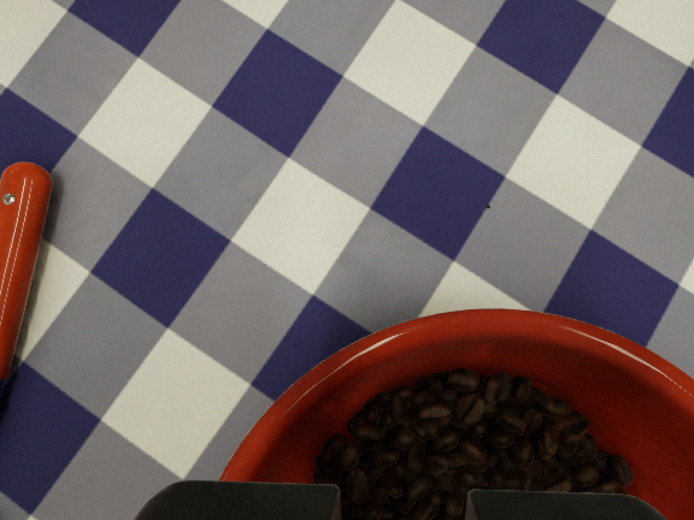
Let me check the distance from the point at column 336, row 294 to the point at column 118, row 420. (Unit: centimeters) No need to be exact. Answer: Approx. 10cm.
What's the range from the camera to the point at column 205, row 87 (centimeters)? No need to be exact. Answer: Approx. 19cm.
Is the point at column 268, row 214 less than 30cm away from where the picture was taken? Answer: Yes.
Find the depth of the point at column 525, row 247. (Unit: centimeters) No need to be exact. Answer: Approx. 17cm.
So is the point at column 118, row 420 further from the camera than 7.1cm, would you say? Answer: Yes.
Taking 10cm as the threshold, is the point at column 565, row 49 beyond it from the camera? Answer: Yes.
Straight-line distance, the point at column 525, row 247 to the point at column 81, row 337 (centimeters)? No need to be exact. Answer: Approx. 18cm.
